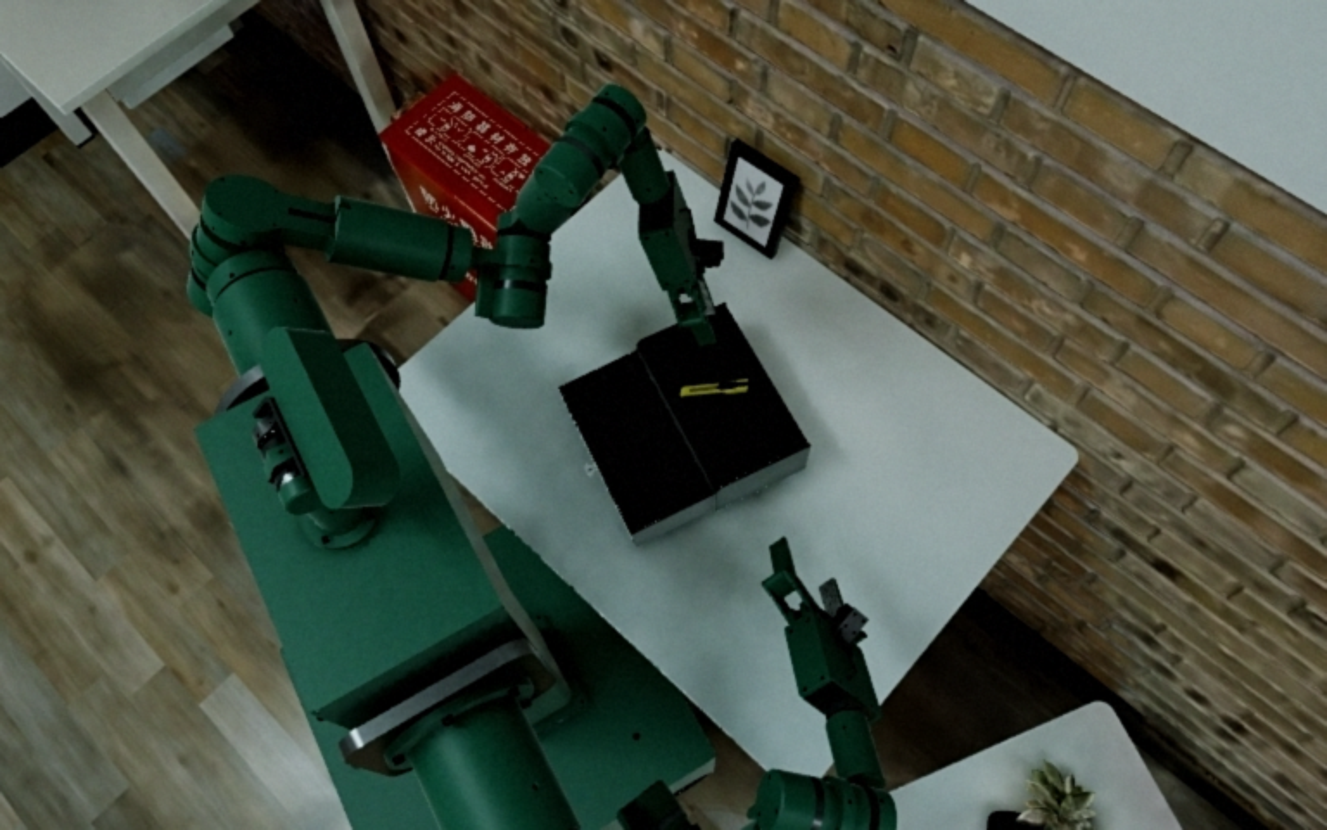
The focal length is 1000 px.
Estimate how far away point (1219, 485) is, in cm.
123.2
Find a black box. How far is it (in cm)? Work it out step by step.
Position in the image: (730, 455)
Edge pixels: (587, 472), (770, 380)
Apparent size = sqrt((770 - 587)**2 + (472 - 380)**2) = 205 px
Actual size ~ 27.8 cm
Depth = focal length * actual size / apparent size = 1000 * 27.8 / 205 = 135.6 cm
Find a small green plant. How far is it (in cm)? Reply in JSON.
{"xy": [1065, 801], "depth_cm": 144.4}
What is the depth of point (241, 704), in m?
2.03
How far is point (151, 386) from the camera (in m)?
2.34
